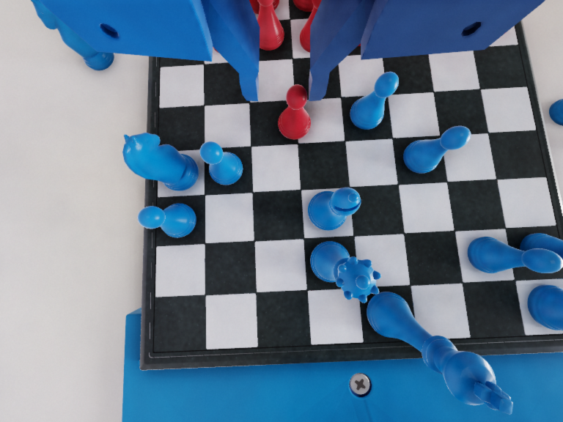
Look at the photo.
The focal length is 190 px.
Estimate the true distance between the blue knight near (152, 159) and the red pawn near (290, 128). [millimetres] Just the number.
Answer:
54
Estimate the true distance between the blue king near (464, 379) and the blue pawn near (423, 157). [millimetres] Just the number.
Answer:
72
Estimate the true distance between the surface at (144, 131) and the surface at (269, 258). [millimetres] Just the number.
Answer:
101
Estimate the true distance between the surface at (188, 219) and the surface at (97, 352). [millimetres] Just the number.
Answer:
87
Estimate the true distance between the surface at (415, 126) and the surface at (81, 416). [millimetres] Just the number.
Answer:
211
